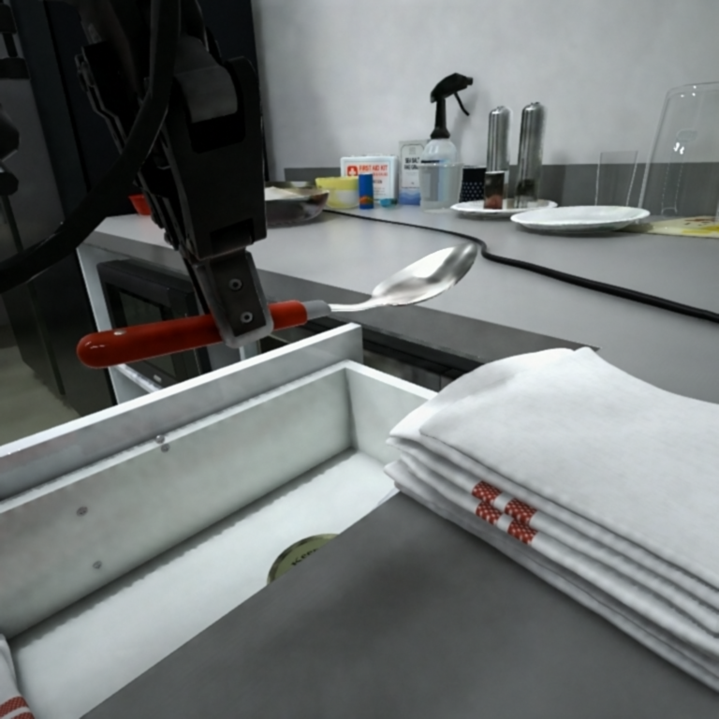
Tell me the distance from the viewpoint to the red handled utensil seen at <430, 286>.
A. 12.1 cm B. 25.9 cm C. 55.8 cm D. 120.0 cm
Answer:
B.
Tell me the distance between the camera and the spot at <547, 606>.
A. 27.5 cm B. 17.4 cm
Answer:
B.
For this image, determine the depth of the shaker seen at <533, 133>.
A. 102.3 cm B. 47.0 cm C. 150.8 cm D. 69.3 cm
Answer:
A.
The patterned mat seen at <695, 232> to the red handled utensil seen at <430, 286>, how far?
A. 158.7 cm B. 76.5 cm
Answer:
B.
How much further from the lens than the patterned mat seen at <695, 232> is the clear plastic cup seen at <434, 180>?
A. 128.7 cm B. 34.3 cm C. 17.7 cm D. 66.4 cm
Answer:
B.
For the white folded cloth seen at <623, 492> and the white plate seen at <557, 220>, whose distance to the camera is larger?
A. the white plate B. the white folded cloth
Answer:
A.
